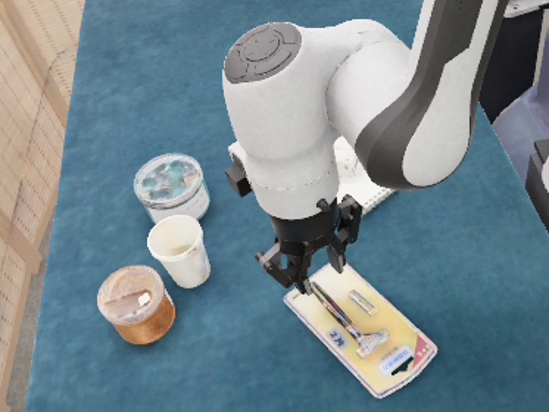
The depth of the brown round jar seen at x=144, y=331 is 82 centimeters.
The photo places the white paper cup seen at x=175, y=249 at a depth of 91 centimeters.
From the lens, the yellow razor package seen at x=348, y=321 is about 79 centimeters away.
From where the picture was taken, the surface at x=546, y=156 is about 92 centimeters away.
The depth at the surface at x=50, y=75 is 203 centimeters.
The surface at x=50, y=111 lies at roughly 208 centimeters from the camera.
The distance between the lens and the surface at x=423, y=28 is 47 centimeters.
The camera sees the surface at x=445, y=38 at a depth of 46 centimeters.
